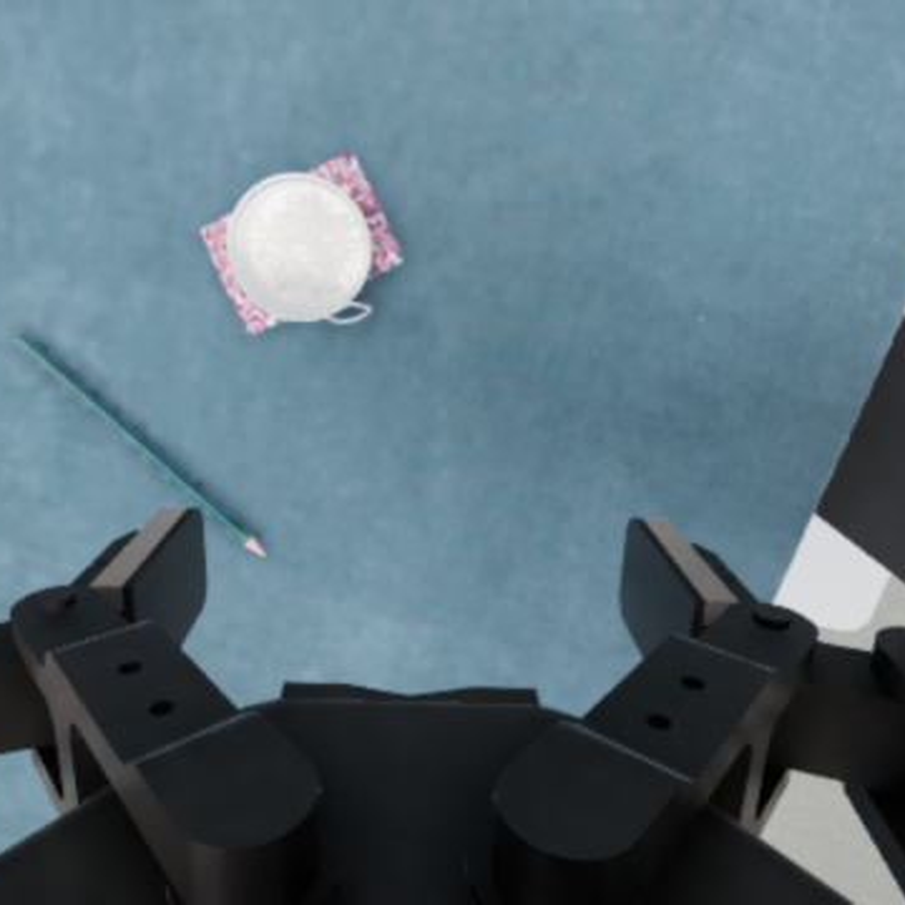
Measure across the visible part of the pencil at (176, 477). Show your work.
Physical size ≈ 17.0 cm
Edge pixels: (17, 337), (267, 558)
Size in the image = √((267 - 17)² + (558 - 337)²) = 334 px
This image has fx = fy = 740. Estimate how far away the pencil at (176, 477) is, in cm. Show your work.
Depth = focal length × physical size / size in the image = 740 × 17.0 / 334 = 37.7 cm
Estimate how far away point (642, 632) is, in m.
0.136
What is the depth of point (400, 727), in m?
0.082
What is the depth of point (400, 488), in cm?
39.9
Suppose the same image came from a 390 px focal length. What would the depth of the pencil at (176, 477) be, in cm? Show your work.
Depth = focal length × physical size / size in the image = 390 × 17.0 / 334 = 19.9 cm
